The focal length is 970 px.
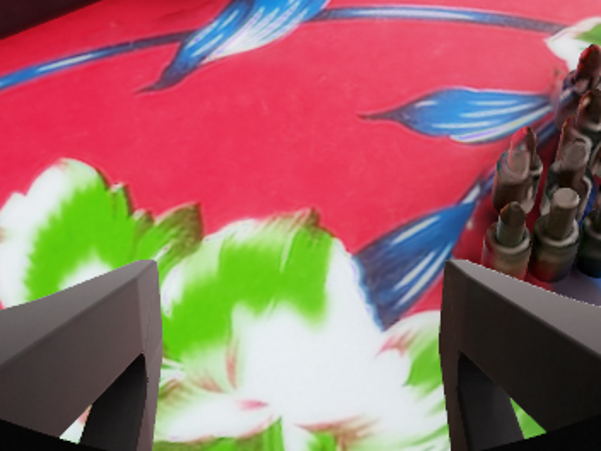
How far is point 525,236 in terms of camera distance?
0.23 meters

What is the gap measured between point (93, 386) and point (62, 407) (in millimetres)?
10

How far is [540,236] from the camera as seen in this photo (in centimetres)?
23.0

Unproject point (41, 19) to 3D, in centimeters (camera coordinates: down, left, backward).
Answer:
(-6.3, 7.9, -29.7)

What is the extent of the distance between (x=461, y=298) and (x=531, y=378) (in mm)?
29

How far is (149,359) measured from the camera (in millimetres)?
124

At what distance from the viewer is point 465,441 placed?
117mm

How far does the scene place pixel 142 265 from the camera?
12.3 centimetres

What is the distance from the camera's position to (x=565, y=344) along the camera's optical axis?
8.0 cm

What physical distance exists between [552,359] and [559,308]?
0.01 m

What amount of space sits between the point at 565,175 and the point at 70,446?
0.23 meters

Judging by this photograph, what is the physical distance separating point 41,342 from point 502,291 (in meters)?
0.05

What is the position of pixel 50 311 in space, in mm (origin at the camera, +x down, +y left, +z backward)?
(8, 23, -91)

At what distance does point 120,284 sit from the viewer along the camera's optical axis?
0.353 feet

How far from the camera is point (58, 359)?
0.272 ft

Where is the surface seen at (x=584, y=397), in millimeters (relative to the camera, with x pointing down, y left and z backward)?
(13, -22, -76)

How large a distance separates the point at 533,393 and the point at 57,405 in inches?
1.67

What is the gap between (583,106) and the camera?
0.24 metres
